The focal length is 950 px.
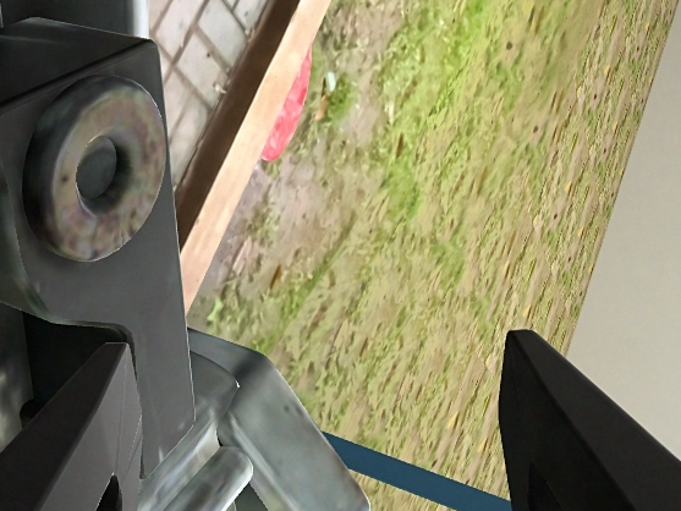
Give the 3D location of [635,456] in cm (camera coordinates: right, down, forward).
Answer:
(2.4, 1.7, 8.2)

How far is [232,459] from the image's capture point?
0.222 meters

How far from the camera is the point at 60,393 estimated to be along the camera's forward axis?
96mm

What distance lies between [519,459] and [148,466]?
78 mm

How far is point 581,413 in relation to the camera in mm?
90

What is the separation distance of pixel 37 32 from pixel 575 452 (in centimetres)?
9.7

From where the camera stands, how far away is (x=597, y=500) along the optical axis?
0.269 feet

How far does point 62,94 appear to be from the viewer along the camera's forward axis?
0.396 feet

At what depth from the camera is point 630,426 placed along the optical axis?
8.7 cm

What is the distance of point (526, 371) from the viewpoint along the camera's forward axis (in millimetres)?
102

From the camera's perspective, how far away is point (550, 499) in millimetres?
104

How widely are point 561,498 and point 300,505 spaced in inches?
5.95

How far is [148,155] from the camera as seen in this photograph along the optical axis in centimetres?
13.5

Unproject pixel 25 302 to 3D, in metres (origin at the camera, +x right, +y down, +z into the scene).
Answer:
(-0.043, 0.006, 0.130)

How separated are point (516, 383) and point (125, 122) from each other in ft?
0.204

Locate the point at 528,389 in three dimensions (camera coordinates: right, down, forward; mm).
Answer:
(19, 14, 101)
